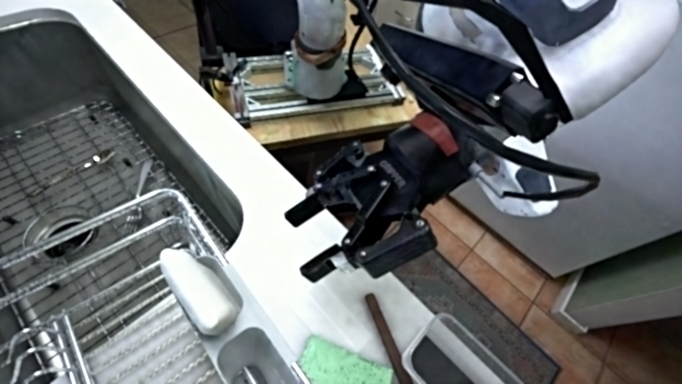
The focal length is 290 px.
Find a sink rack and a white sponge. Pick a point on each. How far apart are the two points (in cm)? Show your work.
Sink rack: pixel (96, 122), depth ≈ 78.2 cm
White sponge: pixel (210, 293), depth ≈ 23.1 cm
Gap across the image ≈ 61.4 cm
Depth gap = 78.2 - 23.1 = 55.1 cm
Straight-line distance = sqrt(gap across the image^2 + depth gap^2) = sqrt(61.4^2 + 55.1^2) = 82.5 cm
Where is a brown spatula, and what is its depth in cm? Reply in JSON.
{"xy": [376, 315], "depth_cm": 37.7}
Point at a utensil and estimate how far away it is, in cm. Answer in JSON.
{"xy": [109, 153], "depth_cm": 70.4}
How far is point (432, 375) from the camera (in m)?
0.358
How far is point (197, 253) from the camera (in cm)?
39.4
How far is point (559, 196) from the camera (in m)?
0.162
